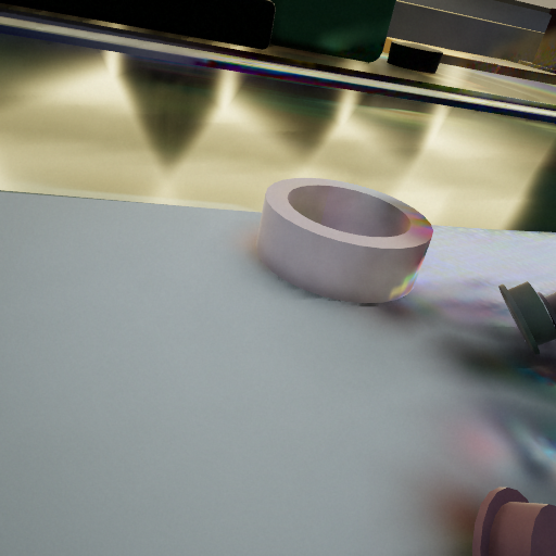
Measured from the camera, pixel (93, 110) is 31.6 centimeters away.
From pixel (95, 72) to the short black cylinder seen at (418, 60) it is 53.9 centimeters.
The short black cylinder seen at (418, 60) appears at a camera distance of 78.2 centimeters.
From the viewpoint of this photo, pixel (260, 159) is 29.3 centimeters away.
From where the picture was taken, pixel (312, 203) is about 18.3 centimeters away.
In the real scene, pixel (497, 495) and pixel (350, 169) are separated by 25.0 centimeters, point to point.
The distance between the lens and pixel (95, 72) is 41.4 centimeters.
